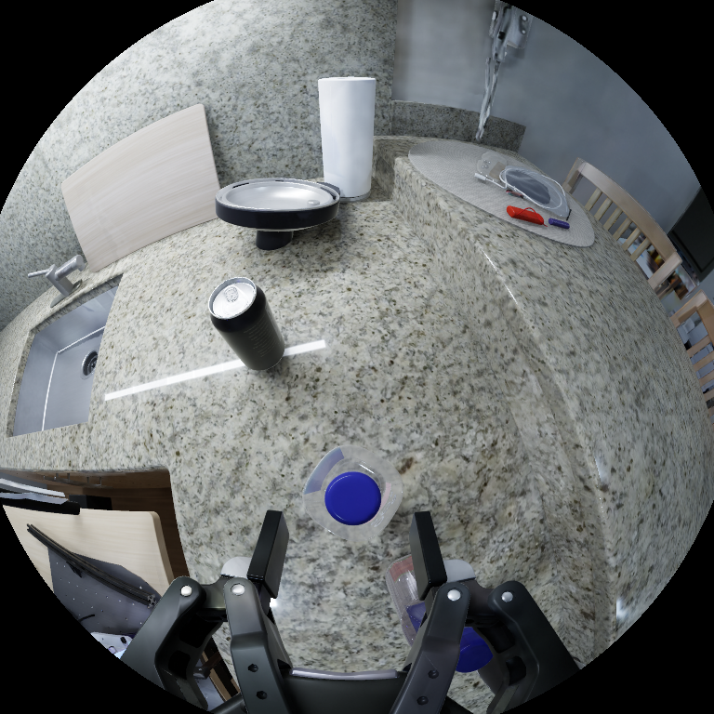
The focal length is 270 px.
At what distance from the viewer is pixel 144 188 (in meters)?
0.392

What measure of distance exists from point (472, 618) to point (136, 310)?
61.8 cm

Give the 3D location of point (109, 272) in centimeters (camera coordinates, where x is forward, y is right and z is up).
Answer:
(45.8, -65.7, 22.3)

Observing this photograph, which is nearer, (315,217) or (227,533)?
(227,533)

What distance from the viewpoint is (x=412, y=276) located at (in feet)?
1.388

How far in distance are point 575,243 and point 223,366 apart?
24.37 inches

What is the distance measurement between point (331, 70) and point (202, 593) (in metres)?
0.760

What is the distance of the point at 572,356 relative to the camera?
0.228 metres

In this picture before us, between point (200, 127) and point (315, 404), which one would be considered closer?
point (315, 404)

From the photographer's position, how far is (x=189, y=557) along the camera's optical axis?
222mm

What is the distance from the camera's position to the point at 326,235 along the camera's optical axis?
18.54 inches

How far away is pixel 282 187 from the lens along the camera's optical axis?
1.525ft

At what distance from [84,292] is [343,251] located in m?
0.727

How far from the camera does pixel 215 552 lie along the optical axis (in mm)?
231

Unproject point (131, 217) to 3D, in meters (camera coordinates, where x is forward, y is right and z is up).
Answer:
(0.422, -0.559, 0.347)

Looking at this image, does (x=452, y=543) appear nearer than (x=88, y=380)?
Yes

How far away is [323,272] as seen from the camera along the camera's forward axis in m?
0.424
